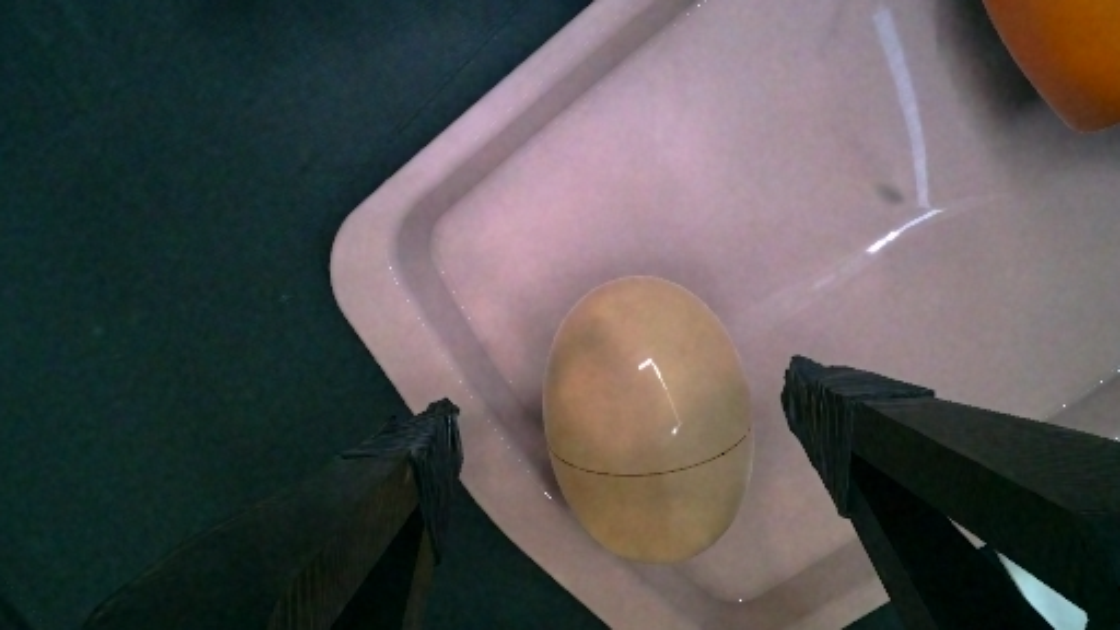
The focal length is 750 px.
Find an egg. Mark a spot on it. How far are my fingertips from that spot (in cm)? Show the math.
Where the fingertips would meet: at (620, 394), depth ≈ 14.9 cm
Egg: at (666, 405), depth ≈ 13.4 cm
Ahead = object depth - fingertip depth = 13.4 - 14.9 = -1.5 cm
Right of the fingertips ≈ 0.7 cm
Down from the fingertips ≈ 0.1 cm
Total distance = √(ahead² + right² + down²) = √((-1.5)² + 0.7² + 0.1²) = 1.7 cm
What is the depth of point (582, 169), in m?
0.164
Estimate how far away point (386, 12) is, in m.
0.158
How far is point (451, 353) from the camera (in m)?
0.167
